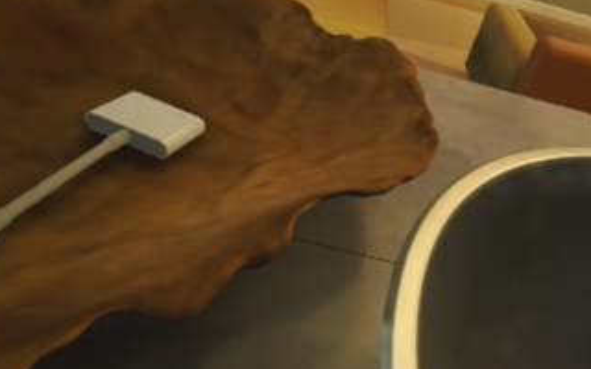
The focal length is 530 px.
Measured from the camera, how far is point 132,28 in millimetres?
268

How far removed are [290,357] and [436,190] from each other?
126 millimetres

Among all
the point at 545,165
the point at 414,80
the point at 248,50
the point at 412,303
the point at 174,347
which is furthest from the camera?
the point at 248,50

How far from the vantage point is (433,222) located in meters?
0.104

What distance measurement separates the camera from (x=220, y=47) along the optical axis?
0.879ft

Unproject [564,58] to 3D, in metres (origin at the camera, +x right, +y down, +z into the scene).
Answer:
(0.757, -0.358, 1.432)

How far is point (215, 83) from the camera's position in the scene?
0.256 metres

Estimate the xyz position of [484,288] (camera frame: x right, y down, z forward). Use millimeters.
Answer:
(52, 29, 142)

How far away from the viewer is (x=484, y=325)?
0.476 feet

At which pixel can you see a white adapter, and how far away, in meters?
(137, 122), 0.220 meters

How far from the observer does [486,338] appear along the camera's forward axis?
0.479 feet

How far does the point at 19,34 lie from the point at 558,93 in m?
1.537

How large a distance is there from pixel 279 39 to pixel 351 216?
98mm

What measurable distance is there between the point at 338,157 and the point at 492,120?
0.586ft

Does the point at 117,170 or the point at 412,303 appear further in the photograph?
the point at 117,170

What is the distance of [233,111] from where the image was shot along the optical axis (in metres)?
0.246

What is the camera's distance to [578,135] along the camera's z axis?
346 mm

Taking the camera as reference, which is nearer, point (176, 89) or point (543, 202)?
point (543, 202)
